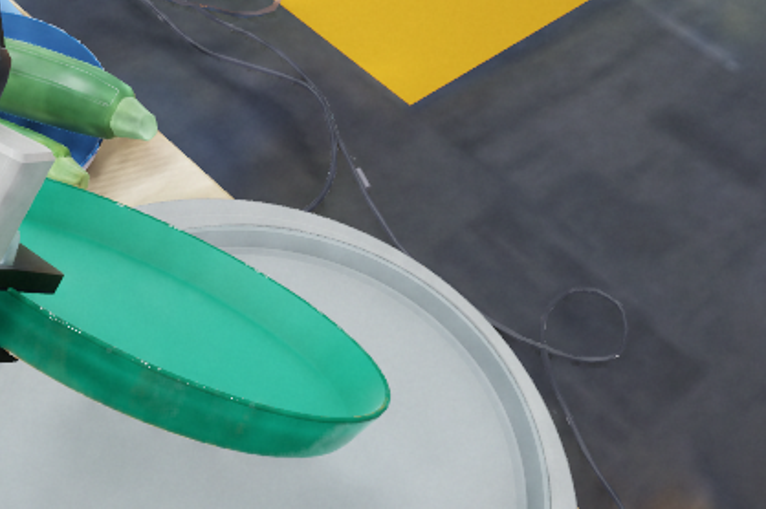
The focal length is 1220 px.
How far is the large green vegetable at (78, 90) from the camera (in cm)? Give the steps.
Real span: about 4.4 cm
Edges: (67, 131), (87, 62)
Apparent span = sqrt((87 - 67)^2 + (131 - 62)^2) = 72 px
Depth = focal length * real span / apparent span = 1220 * 4.4 / 72 = 74.6 cm
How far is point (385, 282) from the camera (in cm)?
71.4
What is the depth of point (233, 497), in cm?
61.1
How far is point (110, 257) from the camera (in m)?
0.51
